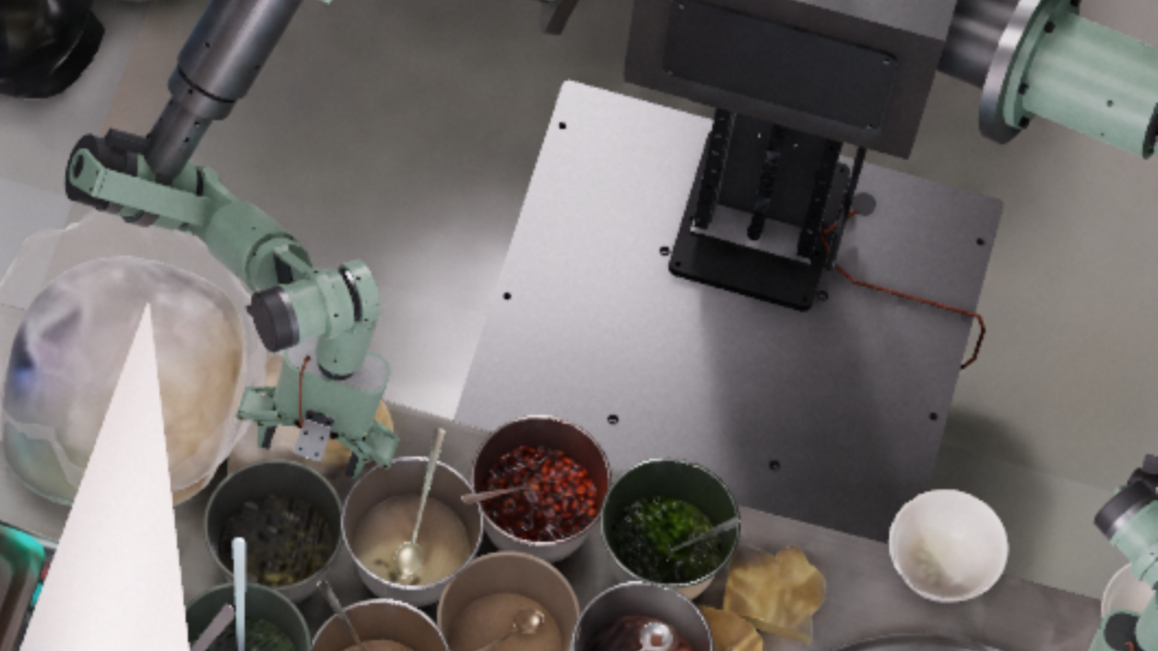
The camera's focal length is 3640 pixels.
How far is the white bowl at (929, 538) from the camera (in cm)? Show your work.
True span: about 11.4 cm
Edge pixels: (889, 546), (1007, 546)
Apparent span = 1007 - 889 = 118 px
Depth = focal length * true span / apparent span = 3640 * 11.4 / 118 = 351.7 cm
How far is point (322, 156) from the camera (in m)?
4.613
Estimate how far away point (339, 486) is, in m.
3.559
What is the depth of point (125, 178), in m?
3.384
